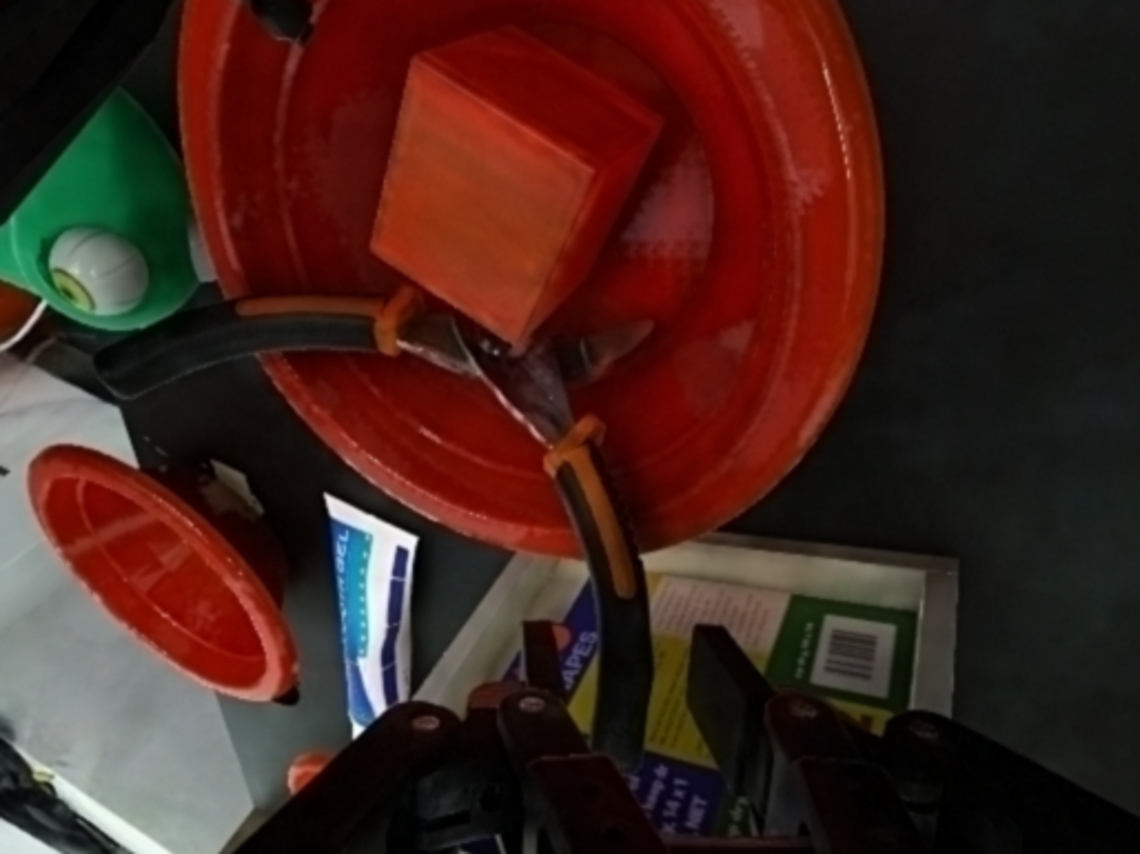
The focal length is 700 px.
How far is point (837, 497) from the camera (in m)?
0.21
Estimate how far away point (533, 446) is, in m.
0.22
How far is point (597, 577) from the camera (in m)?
0.17
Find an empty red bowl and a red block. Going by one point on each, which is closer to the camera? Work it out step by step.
Empty red bowl: at (229, 573), depth: about 32.1 cm
Red block: at (506, 154), depth: about 14.7 cm
Compare the depths: 14.7 < 32.1
Answer: red block
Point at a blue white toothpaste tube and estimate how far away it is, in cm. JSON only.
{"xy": [373, 566], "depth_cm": 32.8}
